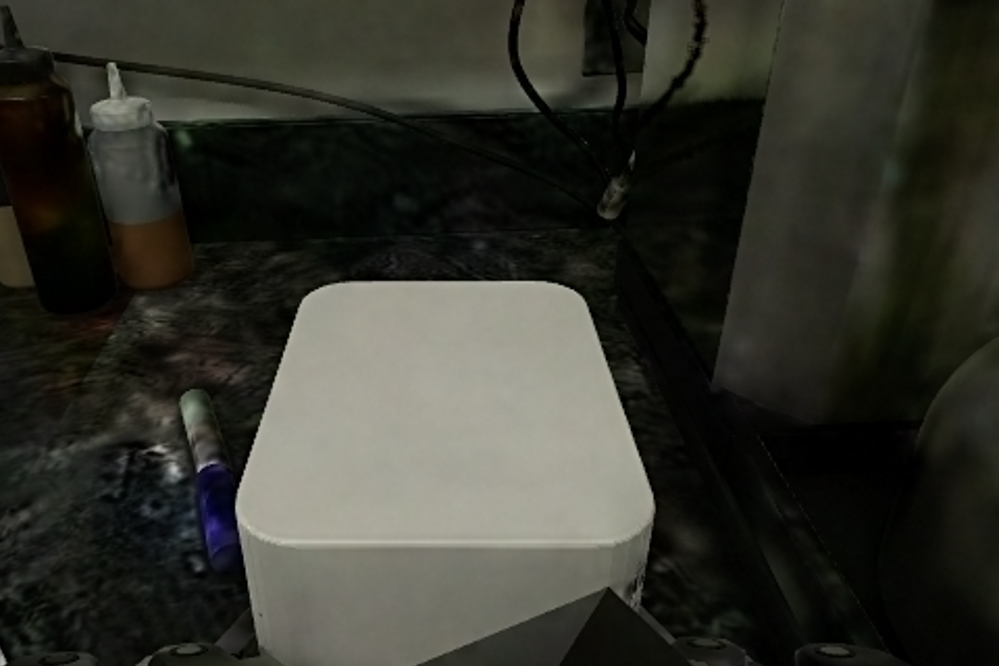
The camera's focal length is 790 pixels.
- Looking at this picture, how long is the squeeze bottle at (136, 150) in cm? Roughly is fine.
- Estimated 16 cm.
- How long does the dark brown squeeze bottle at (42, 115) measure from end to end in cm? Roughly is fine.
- Estimated 21 cm.
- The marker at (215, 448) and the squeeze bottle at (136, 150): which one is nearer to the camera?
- The marker is in front.
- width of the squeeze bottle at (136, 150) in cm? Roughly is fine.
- 5 cm
